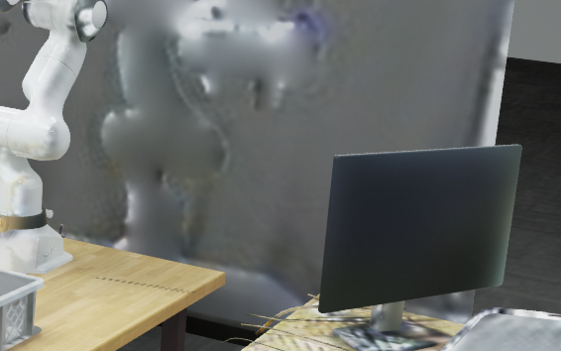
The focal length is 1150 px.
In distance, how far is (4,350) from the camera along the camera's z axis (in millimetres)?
2254

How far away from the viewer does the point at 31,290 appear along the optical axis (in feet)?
7.573

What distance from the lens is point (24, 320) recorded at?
2.333 metres

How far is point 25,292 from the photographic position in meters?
2.289

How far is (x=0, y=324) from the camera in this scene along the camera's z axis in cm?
223.2
